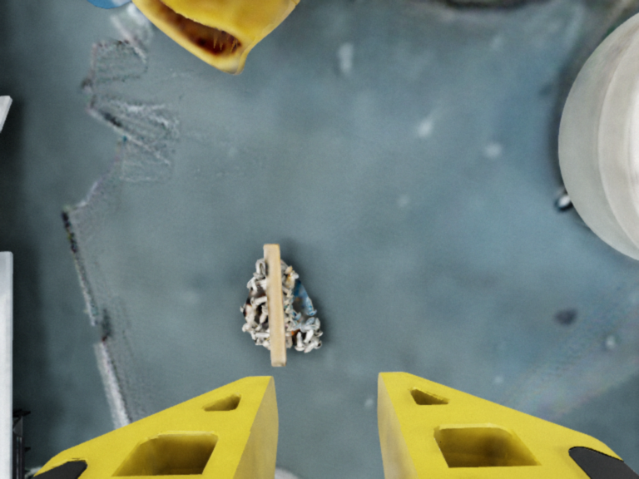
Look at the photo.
the wooden stick at (278, 358) observed depth: 18.1 centimetres
more distant of the spot at (324, 316) / the spot at (111, 454): the spot at (324, 316)
closer to camera (the spot at (465, 458) vs the spot at (528, 150)): the spot at (465, 458)
range to the spot at (54, 30): 18.2 centimetres
the spot at (595, 12) depth (from camera): 16.6 centimetres
distance from camera to the spot at (465, 7): 16.9 centimetres
the spot at (111, 454) → the wooden stick at (278, 358) length: 11.7 centimetres
